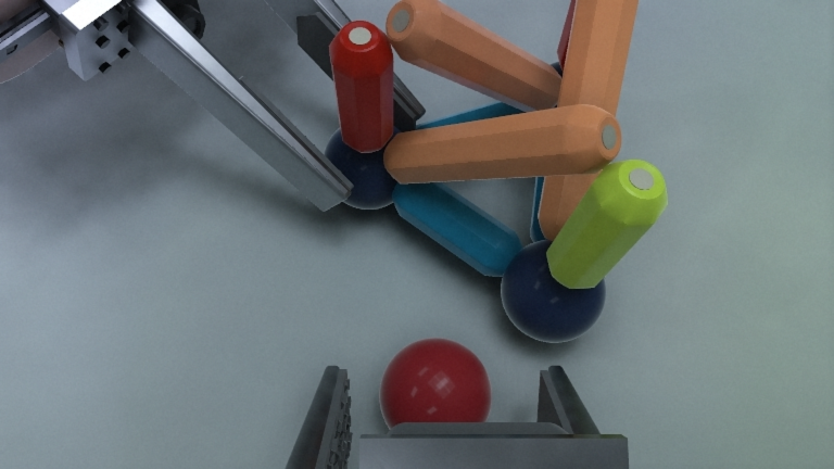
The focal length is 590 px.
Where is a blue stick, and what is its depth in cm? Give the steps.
Pixel: (451, 220)
Edges: (441, 244), (469, 200)
Span in the image = sqrt((469 - 441)^2 + (244 - 200)^2) = 52 px
Real span: about 1.8 cm
Depth = focal length * real span / span in the image = 590 * 1.8 / 52 = 20.4 cm
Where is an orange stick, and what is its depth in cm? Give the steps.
Pixel: (492, 141)
Edges: (500, 116), (503, 177)
Span in the image = sqrt((503 - 500)^2 + (177 - 116)^2) = 61 px
Real span: about 1.7 cm
Depth = focal length * real span / span in the image = 590 * 1.7 / 61 = 16.4 cm
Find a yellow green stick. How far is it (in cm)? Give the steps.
Pixel: (631, 199)
Edges: (578, 203), (634, 244)
Span in the image = sqrt((634 - 578)^2 + (244 - 203)^2) = 69 px
Real span: about 1.7 cm
Depth = focal length * real span / span in the image = 590 * 1.7 / 69 = 14.5 cm
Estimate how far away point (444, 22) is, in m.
0.16
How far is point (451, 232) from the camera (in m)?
0.20
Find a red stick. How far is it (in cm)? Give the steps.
Pixel: (357, 117)
Edges: (334, 90), (392, 82)
Span in the image = sqrt((392 - 334)^2 + (90 - 82)^2) = 59 px
Real span: about 1.7 cm
Depth = focal length * real span / span in the image = 590 * 1.7 / 59 = 17.0 cm
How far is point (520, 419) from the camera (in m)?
0.19
